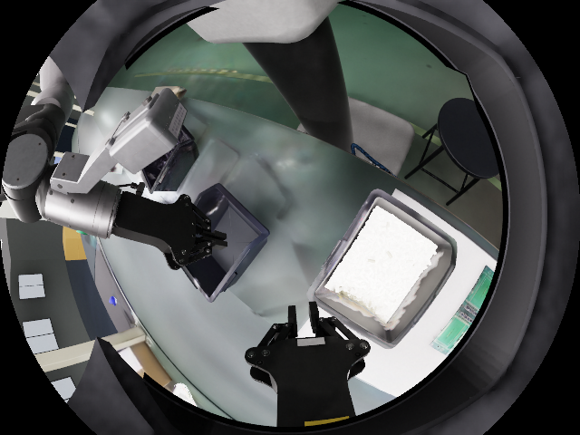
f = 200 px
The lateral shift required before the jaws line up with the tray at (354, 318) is 6.6 centimeters right.
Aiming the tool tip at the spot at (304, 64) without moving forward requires 1.0 centimeters right and 28.7 centimeters up.
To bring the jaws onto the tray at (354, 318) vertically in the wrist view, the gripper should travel 3.5 centimeters down.
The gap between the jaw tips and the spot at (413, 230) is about 17.2 centimeters.
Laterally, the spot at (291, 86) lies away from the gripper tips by 0.7 centimeters left.
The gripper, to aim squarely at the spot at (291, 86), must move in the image up.
